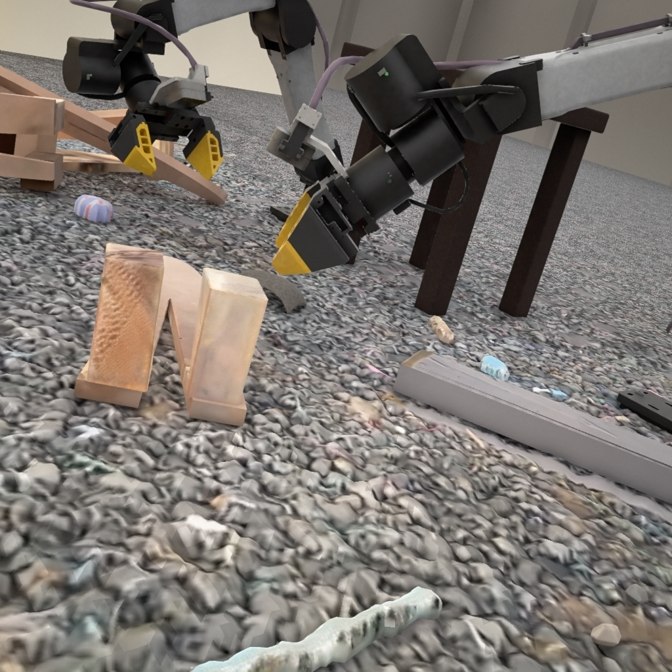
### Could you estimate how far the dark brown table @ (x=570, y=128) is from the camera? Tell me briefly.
123.8 cm from the camera.

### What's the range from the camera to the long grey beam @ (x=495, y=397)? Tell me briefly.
83.9 cm, roughly.

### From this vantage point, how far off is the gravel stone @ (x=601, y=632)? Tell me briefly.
53.7 cm.

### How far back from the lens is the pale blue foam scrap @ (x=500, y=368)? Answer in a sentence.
I'd estimate 100.5 cm.

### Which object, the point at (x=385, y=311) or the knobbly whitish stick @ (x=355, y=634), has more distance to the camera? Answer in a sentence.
The point at (x=385, y=311) sits farther back.

